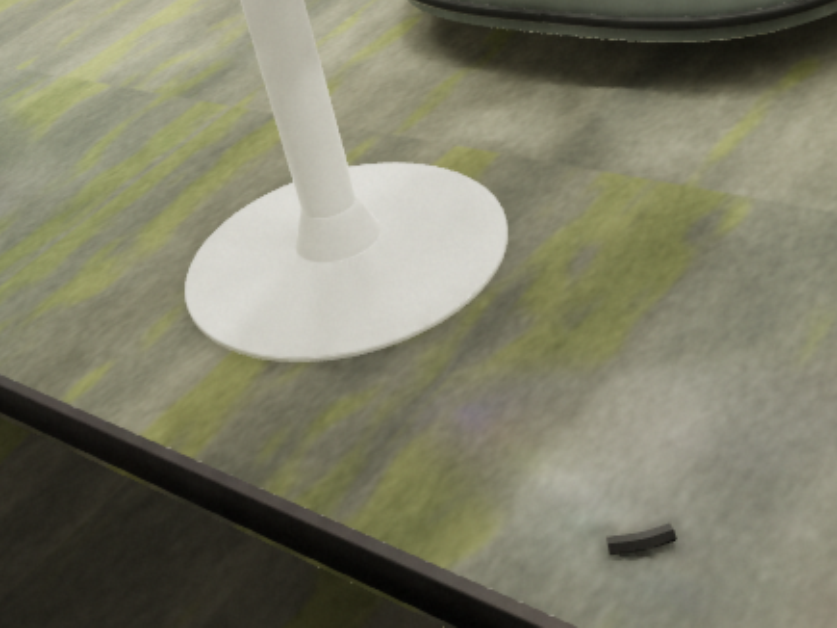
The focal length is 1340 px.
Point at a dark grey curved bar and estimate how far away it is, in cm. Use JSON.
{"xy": [662, 538], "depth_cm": 84.4}
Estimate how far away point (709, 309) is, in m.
1.027
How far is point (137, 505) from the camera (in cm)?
101.5
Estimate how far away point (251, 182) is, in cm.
138.4
